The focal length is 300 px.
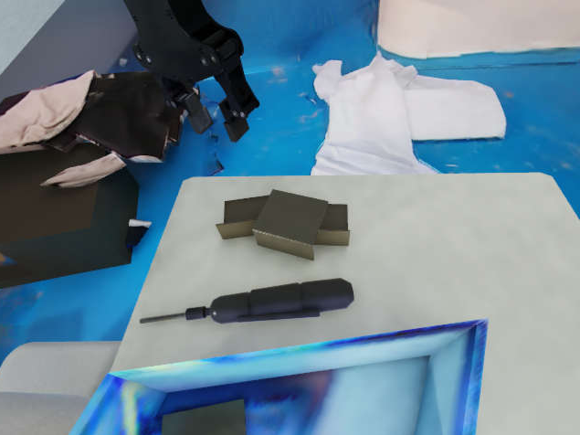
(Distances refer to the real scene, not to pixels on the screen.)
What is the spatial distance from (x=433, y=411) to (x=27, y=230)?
1.403 metres

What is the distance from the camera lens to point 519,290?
343 mm

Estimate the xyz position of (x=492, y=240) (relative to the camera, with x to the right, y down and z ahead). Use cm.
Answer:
(25.6, 2.8, 38.1)

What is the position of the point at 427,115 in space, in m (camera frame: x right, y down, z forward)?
(0.780, -0.580, 1.668)

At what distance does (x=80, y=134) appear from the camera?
1.275 meters

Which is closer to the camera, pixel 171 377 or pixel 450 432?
pixel 450 432

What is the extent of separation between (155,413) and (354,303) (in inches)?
9.17

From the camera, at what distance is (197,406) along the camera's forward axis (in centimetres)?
30.5

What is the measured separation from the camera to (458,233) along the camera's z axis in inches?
15.40

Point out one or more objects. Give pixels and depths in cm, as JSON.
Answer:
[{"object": "white folded sheet", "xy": [439, 106], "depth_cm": 169.1}, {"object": "pinkish cloth", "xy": [10, 130], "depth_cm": 122.0}, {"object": "black power screwdriver", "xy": [296, 302], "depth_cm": 32.6}, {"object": "bracket", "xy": [289, 214], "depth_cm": 38.4}]

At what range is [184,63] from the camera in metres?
0.201

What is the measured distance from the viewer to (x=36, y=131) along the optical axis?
1198 millimetres

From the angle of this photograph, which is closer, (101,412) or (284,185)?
(101,412)

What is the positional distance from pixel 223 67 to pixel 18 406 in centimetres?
78.1

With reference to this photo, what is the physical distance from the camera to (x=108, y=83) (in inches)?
60.73

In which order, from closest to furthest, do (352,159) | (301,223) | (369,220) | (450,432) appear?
(450,432) → (301,223) → (369,220) → (352,159)

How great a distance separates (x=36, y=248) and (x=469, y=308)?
4.682ft

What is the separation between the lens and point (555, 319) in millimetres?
323
